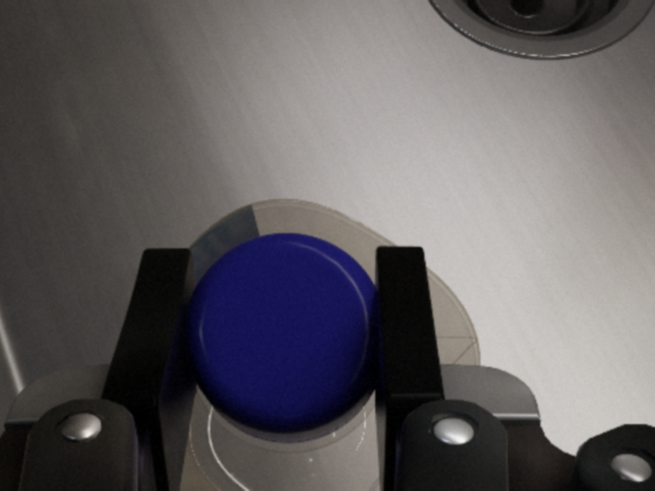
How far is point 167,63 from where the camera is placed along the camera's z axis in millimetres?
448

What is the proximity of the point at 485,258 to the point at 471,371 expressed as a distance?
0.925ft

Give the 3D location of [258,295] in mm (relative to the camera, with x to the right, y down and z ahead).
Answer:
(-10, 7, 139)

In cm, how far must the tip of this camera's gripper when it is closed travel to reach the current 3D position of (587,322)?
26.0

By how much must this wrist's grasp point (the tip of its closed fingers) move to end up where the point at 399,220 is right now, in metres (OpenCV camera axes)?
(0.036, -0.019, 0.257)

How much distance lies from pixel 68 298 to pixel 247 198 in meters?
0.08

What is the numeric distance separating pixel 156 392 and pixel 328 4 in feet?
1.20

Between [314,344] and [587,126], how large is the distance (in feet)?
1.06

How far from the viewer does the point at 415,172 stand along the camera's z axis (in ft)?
1.39

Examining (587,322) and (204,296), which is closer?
(204,296)

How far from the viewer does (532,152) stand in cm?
42.7

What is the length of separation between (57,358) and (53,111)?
115 millimetres

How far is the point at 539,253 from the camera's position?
405 mm

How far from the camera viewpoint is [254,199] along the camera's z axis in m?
0.42

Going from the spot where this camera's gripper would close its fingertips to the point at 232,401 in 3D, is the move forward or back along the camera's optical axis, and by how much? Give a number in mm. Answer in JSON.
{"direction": "back", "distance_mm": 20}

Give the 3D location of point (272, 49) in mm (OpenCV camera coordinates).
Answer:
(-25, -89, 451)

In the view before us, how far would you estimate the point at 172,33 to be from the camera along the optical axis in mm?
456

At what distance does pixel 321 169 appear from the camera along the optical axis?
1.391ft

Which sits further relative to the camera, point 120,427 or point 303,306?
point 303,306

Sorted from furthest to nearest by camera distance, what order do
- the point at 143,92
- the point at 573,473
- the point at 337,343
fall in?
the point at 143,92, the point at 337,343, the point at 573,473

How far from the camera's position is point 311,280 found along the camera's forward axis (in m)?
0.14

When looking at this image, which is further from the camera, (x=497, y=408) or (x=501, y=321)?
(x=501, y=321)

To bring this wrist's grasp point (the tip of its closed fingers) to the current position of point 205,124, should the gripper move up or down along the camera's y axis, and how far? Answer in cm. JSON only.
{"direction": "up", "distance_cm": 6.2}

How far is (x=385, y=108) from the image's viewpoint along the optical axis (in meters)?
0.44

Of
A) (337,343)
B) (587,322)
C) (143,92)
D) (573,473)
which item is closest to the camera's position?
(573,473)

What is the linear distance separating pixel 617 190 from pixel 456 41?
10.1cm

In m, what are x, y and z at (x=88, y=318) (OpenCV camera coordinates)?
(-0.095, 0.029, 0.395)
